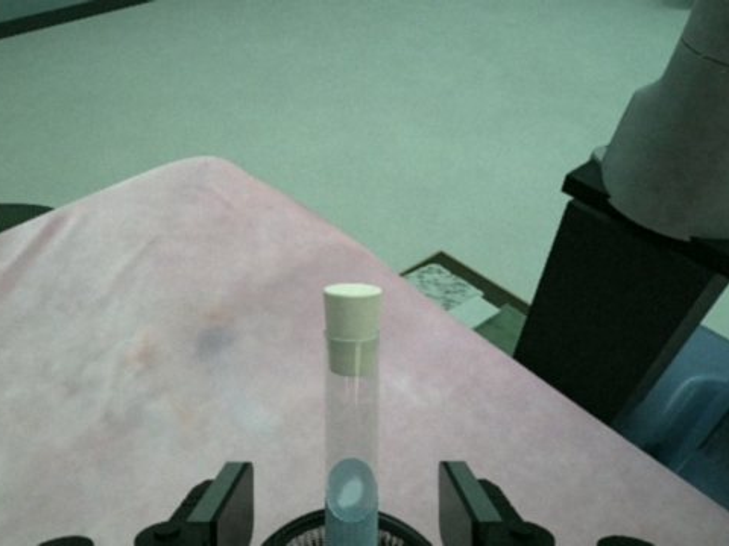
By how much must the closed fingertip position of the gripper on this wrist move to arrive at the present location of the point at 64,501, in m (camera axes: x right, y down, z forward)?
(-0.175, 0.075, 0.159)

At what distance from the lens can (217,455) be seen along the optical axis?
1.054 ft

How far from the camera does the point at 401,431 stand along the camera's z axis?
0.34m

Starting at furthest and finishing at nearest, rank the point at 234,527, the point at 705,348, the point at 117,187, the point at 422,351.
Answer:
the point at 705,348
the point at 117,187
the point at 422,351
the point at 234,527

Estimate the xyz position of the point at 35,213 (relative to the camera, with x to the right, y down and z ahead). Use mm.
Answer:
(-628, -115, 946)

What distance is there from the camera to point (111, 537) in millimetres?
285

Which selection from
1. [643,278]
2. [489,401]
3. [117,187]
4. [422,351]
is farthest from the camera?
[117,187]

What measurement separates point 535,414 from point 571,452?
0.102ft

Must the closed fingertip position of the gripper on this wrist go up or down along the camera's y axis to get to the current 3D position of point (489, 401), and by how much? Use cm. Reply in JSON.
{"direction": "down", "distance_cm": 2.5}

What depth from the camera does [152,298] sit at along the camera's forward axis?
41.7 cm

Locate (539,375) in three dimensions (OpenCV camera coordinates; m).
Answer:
(0.228, 0.133, 0.675)

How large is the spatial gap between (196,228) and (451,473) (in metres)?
0.41

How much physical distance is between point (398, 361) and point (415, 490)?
0.09m

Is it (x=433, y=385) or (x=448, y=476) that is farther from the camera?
(x=433, y=385)

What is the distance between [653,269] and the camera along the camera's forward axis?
0.48m

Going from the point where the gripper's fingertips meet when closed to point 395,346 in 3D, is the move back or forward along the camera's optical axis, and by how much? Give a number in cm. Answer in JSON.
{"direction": "forward", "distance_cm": 24.5}

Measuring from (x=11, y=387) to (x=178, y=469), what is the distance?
148mm

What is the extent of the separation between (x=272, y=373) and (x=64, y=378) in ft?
0.49

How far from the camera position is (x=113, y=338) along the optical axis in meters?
0.39

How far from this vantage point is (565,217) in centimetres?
53.0

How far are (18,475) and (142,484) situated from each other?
0.08m

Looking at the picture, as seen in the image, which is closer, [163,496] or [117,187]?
[163,496]

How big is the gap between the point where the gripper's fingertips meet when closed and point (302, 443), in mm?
197

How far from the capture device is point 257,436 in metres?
0.33

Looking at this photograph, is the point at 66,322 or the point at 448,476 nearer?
the point at 448,476

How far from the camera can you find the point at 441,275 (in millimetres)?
982

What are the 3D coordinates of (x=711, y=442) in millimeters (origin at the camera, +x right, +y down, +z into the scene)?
(331, 162, 503)
